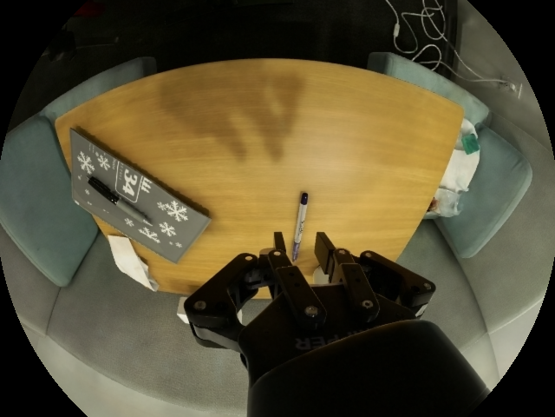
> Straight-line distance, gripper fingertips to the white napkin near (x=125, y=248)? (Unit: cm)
36.4 cm.
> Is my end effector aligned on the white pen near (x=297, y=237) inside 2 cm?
No.
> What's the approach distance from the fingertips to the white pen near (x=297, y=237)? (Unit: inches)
4.4 in.
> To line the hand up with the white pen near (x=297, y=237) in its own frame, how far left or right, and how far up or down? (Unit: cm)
1.9 cm right / 4.9 cm down.
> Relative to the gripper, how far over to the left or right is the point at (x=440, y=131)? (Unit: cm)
21.8 cm right.
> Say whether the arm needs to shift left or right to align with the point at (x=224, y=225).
Left.
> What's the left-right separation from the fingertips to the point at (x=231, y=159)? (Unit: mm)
67 mm left.
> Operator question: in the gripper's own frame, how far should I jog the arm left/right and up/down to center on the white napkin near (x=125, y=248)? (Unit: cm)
32.4 cm left / 8.9 cm down.
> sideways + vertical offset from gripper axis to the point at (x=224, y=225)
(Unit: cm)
9.1 cm left / 2.8 cm down.
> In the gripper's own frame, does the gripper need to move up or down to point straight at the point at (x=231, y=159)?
Up.
